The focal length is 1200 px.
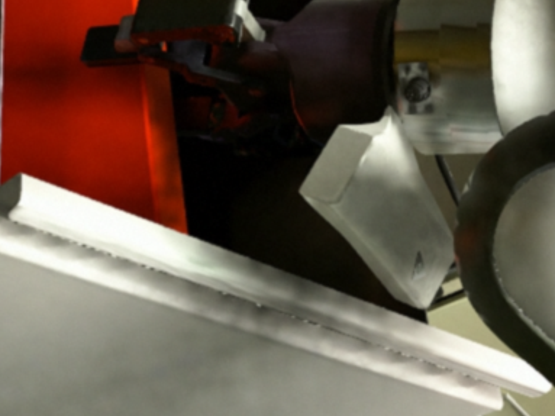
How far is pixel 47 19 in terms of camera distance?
69.9 cm

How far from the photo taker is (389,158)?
21.32 inches

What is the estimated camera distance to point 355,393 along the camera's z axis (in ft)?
2.247

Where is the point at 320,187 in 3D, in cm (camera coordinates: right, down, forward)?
(1.9, -0.9, 52.6)

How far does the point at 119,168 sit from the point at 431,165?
0.767m

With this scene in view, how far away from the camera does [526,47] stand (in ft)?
1.770

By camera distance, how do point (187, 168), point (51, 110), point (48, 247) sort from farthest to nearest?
point (187, 168)
point (51, 110)
point (48, 247)

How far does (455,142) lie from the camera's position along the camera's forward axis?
57.5cm

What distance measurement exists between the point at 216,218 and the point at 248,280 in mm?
380

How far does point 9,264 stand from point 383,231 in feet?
0.564

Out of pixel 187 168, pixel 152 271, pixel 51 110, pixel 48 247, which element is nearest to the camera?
pixel 48 247

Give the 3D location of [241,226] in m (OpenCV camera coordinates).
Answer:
(-0.027, 0.014, 0.900)

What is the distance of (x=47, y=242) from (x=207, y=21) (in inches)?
5.48

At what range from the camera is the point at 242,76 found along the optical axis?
0.614 m

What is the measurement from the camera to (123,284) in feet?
1.751

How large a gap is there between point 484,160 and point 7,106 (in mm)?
310

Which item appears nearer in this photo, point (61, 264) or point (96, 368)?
point (61, 264)

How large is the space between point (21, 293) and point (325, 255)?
0.336 m

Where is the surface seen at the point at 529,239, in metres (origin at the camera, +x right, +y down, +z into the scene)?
(0.093, 0.012, 0.447)

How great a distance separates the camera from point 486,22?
1.790ft

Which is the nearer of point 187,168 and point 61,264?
point 61,264

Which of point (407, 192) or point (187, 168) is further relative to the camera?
point (187, 168)

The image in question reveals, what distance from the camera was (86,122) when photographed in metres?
0.656
